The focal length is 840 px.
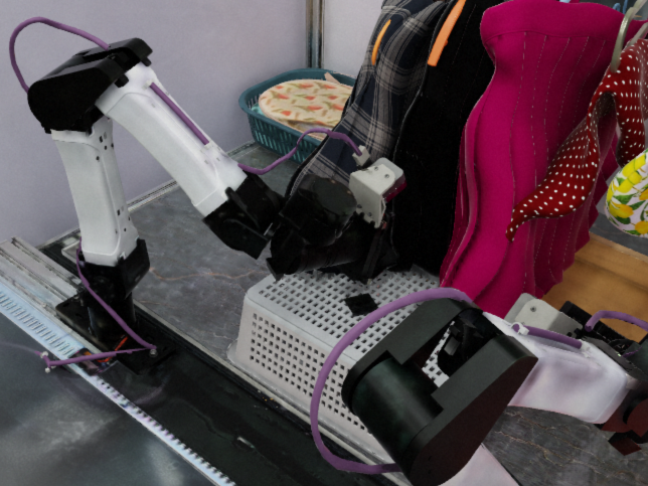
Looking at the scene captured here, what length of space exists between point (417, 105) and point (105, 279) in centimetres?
46.3

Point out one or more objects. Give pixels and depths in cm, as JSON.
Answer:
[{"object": "grey hanger", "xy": [619, 46], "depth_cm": 89.5}]

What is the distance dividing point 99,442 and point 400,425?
1.854ft

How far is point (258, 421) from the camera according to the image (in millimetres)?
1076

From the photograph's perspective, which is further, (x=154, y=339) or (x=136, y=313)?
(x=136, y=313)

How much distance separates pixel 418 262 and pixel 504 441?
0.834ft

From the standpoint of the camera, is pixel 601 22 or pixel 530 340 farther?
pixel 601 22

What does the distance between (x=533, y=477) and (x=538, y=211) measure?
320 mm

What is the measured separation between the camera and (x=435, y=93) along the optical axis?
41.33 inches

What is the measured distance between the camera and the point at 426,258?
1.117 m

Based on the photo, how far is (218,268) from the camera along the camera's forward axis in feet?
4.382

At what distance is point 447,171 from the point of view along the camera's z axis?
3.548ft

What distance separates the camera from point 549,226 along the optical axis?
3.759 feet

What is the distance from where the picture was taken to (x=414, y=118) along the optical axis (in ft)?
3.543

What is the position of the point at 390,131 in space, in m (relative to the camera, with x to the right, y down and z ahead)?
(0.089, -0.149, 1.119)

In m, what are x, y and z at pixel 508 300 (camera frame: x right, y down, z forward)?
(0.222, 0.069, 1.014)

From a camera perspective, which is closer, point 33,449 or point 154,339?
point 33,449

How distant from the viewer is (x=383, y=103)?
1093 mm
